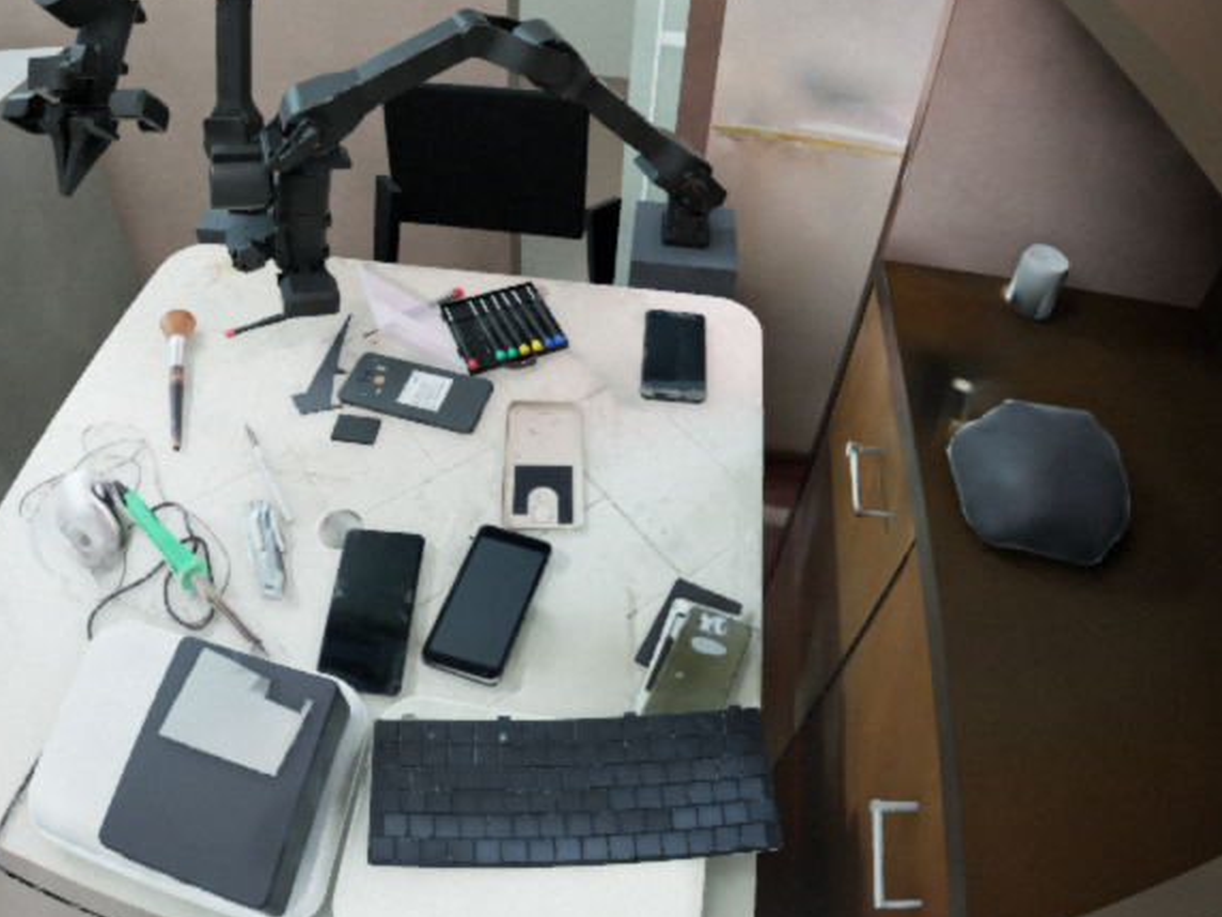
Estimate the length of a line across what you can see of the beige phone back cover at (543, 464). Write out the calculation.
Real span ≈ 7.9 cm
Endpoints: (504, 464), (583, 464)
Span in the image = 583 − 504 = 79 px
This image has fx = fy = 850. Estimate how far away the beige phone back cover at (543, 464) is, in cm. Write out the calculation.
Depth = focal length × real span / span in the image = 850 × 7.9 / 79 = 85.0 cm
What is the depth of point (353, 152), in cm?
154.3
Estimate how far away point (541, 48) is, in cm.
80.8
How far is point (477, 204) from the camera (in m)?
1.279
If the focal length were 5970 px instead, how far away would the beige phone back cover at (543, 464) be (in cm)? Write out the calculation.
Depth = focal length × real span / span in the image = 5970 × 7.9 / 79 = 597.0 cm
